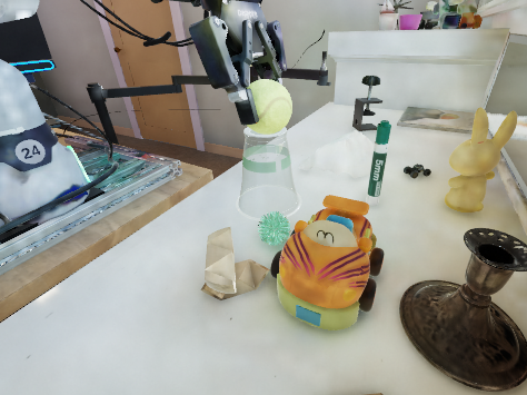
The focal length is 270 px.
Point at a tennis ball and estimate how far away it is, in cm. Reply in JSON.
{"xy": [276, 112], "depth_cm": 30.3}
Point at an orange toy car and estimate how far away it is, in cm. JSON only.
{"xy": [321, 264], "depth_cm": 21.9}
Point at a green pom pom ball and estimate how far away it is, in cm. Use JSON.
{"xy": [267, 234], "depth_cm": 30.2}
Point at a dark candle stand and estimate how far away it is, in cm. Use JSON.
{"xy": [448, 343], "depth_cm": 20.3}
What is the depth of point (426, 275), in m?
0.276
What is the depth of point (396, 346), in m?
0.214
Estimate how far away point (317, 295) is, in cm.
21.3
